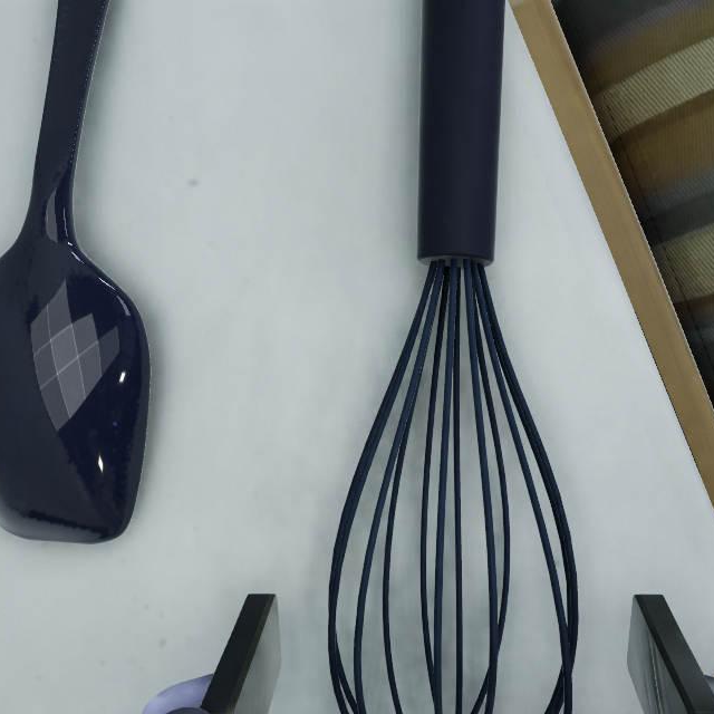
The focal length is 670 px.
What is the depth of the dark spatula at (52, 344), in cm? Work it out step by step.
Physical size: about 13.9 cm
Endpoints: (52, 43), (52, 541)
Size in pixels = 541 - 43 = 498 px
Depth = focal length * physical size / size in pixels = 670 * 13.9 / 498 = 18.7 cm
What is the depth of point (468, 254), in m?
0.170
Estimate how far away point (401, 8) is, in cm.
19.8
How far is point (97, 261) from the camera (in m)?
0.198
